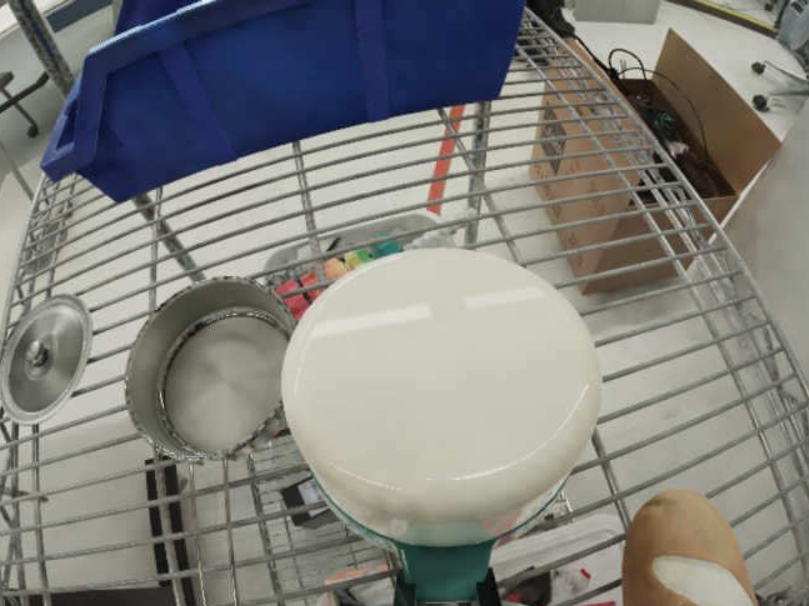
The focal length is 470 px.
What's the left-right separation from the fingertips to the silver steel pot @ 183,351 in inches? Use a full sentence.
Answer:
The lateral move that lines the hand up with the silver steel pot @ 183,351 is 5.8 inches to the left.
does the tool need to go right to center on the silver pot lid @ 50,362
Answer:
no
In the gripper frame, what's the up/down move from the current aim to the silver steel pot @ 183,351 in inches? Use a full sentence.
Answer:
To bring the jaws onto the silver steel pot @ 183,351 vertically in the wrist view, the gripper should travel 3.8 inches up.
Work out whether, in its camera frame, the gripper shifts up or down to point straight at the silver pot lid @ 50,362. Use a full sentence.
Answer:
To face the silver pot lid @ 50,362 head-on, the arm should shift in its camera frame up.
